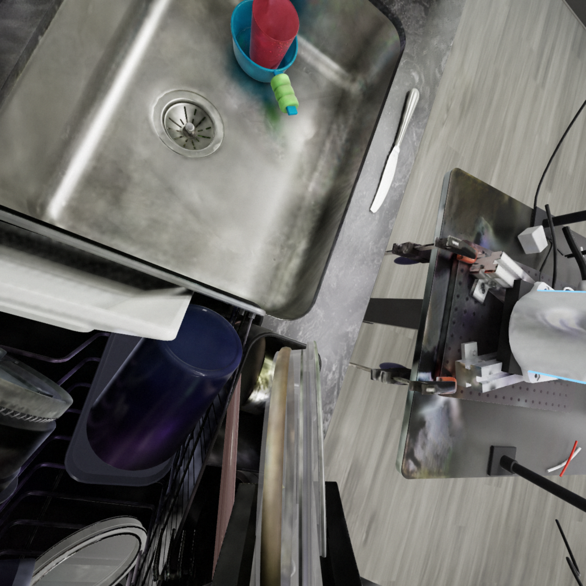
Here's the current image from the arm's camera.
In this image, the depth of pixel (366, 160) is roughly 41.3 cm.
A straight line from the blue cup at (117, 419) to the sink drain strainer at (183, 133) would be 49.1 cm long.
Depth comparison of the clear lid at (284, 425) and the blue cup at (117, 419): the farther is the blue cup.
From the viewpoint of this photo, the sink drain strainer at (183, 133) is 48.2 cm away.
